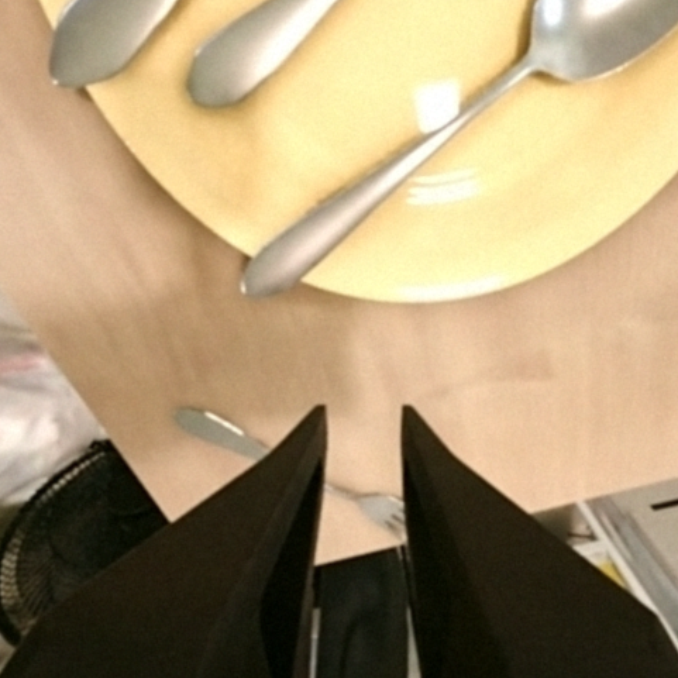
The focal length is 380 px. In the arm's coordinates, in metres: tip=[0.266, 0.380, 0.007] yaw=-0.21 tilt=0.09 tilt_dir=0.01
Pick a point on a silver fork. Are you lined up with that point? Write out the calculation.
Silver fork: at (199, 424)
Going straight down, the gripper lands at: (353, 316)
Error right in the image ≈ -0.079 m
Error up in the image ≈ -0.057 m
Image right, in the arm's axes = (cos(yaw), sin(yaw)) = (cos(-0.21), sin(-0.21)) = (0.978, -0.208)
Image up, in the arm's axes = (-sin(yaw), cos(yaw)) = (0.208, 0.978)
Move = error right * image right + error up * image up = -0.079 * (0.978, -0.208) + (-0.057) * (0.208, 0.978) = (-0.089, -0.039) m
New position = tip + move = (0.266, 0.380) + (-0.089, -0.039) = (0.177, 0.341) m
Length of the move = sqrt((-0.089)^2 + (-0.039)^2) = 0.097 m
Lined up (within 0.02 m)? 0.097 >= 0.02, so no
